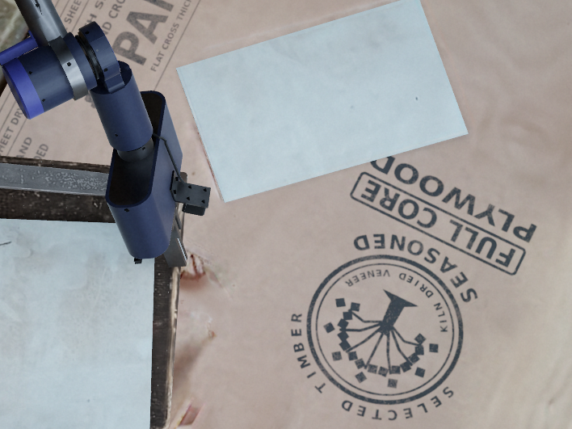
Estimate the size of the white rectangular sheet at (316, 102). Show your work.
Actual span ≈ 33.1 cm
Edges: (201, 137), (442, 64)
Span in pixels = √((442 - 201)² + (137 - 64)²) = 252 px
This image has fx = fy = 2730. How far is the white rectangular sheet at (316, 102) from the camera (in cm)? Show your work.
Distance from the camera = focal length × actual span / span in pixels = 2730 × 33.1 / 252 = 358.6 cm
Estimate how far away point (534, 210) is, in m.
3.475
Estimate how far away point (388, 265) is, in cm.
344.1
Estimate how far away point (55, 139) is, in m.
3.479
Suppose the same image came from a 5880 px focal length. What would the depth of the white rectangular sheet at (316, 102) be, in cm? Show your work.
Distance from the camera = focal length × actual span / span in pixels = 5880 × 33.1 / 252 = 772.3 cm
